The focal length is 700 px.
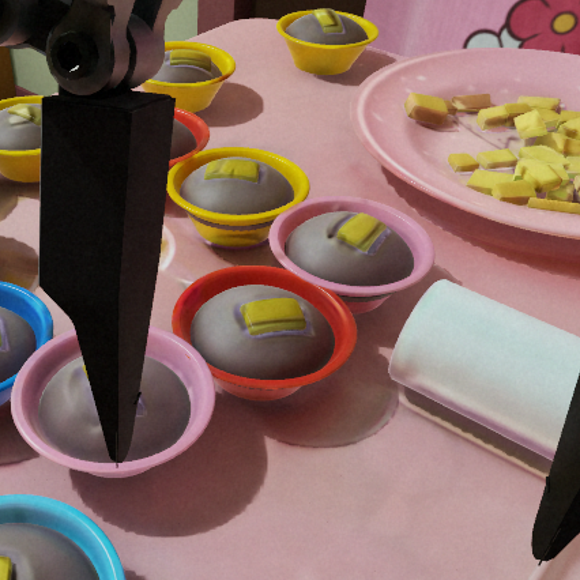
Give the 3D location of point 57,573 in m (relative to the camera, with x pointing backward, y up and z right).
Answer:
(-0.194, -0.085, -0.070)

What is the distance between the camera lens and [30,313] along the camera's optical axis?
11.69 inches

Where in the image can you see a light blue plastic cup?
(3, 509)

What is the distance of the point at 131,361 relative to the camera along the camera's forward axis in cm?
11.1

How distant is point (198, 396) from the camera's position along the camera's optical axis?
0.880 feet

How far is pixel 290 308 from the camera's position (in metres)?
0.298

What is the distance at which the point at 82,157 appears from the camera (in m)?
0.092

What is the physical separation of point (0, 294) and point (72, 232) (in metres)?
0.230

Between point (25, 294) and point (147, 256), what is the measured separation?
21.2 centimetres

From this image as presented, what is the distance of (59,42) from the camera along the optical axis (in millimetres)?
84

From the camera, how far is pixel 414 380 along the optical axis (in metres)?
0.296

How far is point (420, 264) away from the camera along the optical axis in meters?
0.348

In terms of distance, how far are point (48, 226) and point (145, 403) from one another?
167 millimetres

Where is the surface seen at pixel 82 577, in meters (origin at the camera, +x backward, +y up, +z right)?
(-0.199, -0.088, -0.063)
